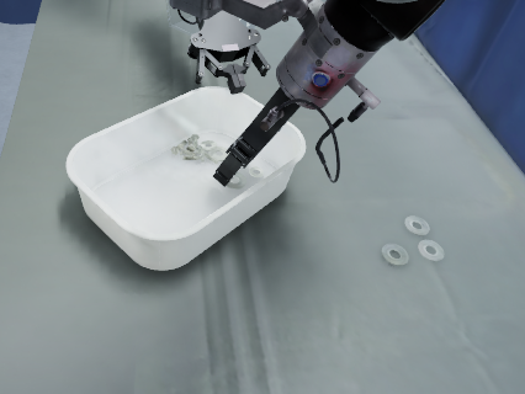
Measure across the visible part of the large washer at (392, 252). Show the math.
Physical size ≈ 2.9 cm
Edges: (385, 245), (404, 264)
Size in the image = √((404 - 385)² + (264 - 245)²) = 27 px
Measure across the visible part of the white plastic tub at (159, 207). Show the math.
Physical size ≈ 16.5 cm
Edges: (147, 110), (234, 228)
Size in the image = √((234 - 147)² + (228 - 110)²) = 147 px
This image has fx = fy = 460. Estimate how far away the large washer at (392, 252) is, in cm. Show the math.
Depth = focal length · physical size / size in the image = 460 · 2.9 / 27 = 49.4 cm
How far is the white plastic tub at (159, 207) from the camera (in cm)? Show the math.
Depth = focal length · physical size / size in the image = 460 · 16.5 / 147 = 51.6 cm
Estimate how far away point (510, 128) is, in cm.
66.3
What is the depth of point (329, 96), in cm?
39.1
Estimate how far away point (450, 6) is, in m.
0.761
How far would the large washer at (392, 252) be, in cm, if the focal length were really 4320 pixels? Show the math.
Depth = focal length · physical size / size in the image = 4320 · 2.9 / 27 = 464.0 cm
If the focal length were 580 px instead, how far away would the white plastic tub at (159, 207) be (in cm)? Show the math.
Depth = focal length · physical size / size in the image = 580 · 16.5 / 147 = 65.1 cm
